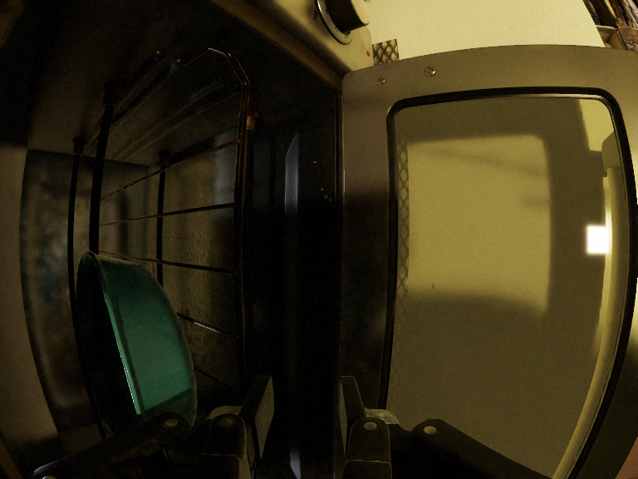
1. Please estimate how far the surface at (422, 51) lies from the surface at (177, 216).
0.286 metres.
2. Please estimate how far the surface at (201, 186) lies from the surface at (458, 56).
0.232 metres.
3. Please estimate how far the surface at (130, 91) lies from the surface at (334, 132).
0.132 metres.
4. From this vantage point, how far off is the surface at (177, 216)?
0.272 metres.
